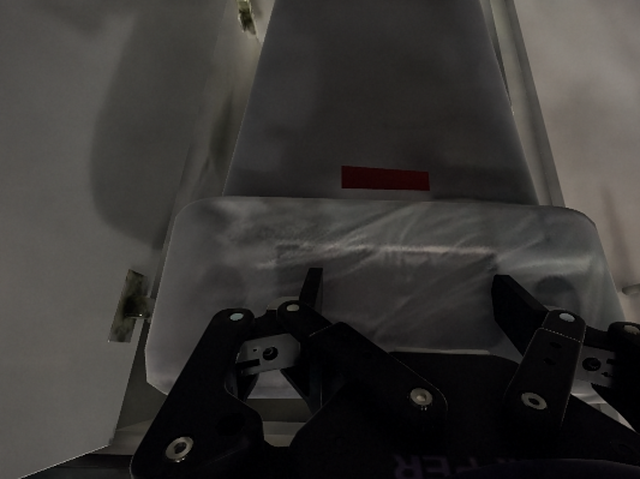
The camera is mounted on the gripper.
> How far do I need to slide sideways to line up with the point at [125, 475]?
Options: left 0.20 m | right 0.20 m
left 0.20 m
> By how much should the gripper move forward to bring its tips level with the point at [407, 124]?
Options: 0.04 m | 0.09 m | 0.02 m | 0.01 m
0.09 m
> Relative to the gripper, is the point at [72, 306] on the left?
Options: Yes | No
Yes
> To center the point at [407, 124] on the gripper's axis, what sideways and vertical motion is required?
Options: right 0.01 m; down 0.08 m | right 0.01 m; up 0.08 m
right 0.01 m; up 0.08 m
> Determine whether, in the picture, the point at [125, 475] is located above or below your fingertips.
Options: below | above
below
